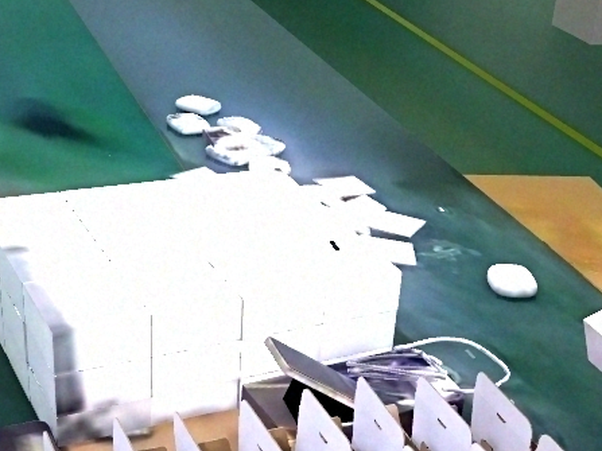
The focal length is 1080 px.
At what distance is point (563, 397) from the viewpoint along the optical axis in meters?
1.30

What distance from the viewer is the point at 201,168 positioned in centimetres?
189.3

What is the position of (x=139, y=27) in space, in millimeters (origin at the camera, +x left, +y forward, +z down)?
(385, 2705, -476)

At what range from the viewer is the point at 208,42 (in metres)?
2.64

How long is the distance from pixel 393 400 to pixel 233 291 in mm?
210

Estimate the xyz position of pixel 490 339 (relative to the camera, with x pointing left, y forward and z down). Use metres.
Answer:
(-0.254, 1.422, 0.153)

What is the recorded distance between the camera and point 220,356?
118.3 cm

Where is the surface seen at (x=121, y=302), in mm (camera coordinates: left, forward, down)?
(185, 1146, 81)

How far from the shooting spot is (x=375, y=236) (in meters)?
1.70

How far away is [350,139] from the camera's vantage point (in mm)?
2101

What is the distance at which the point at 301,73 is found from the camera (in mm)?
2474

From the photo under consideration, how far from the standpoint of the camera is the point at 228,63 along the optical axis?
249.1 centimetres

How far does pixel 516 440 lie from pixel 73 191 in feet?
2.30

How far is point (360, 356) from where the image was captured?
127.5 centimetres
